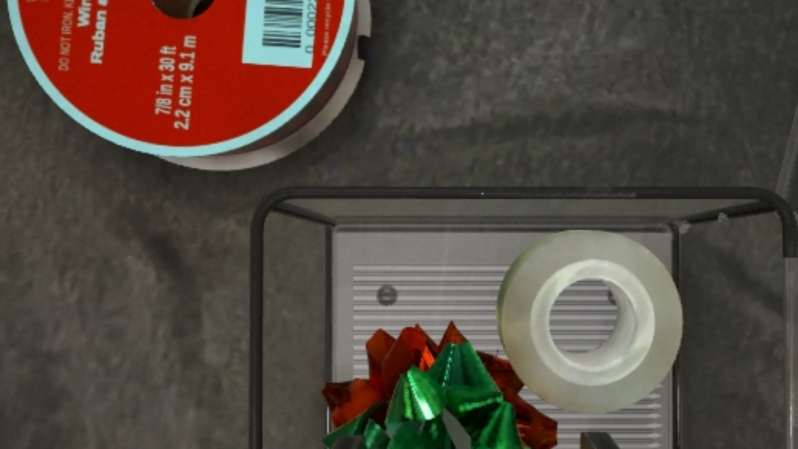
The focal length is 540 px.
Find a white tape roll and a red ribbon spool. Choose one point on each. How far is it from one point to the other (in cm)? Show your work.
White tape roll: pixel (647, 292), depth ≈ 15.7 cm
Red ribbon spool: pixel (290, 43), depth ≈ 15.4 cm
Gap across the image ≈ 12.6 cm
Depth gap = 15.7 − 15.4 = 0.3 cm
Distance = √(gap across the image² + depth gap²) = √(12.6² + 0.3²) = 12.6 cm
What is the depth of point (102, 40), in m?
0.15
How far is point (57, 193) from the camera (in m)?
0.18
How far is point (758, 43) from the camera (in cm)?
18.1
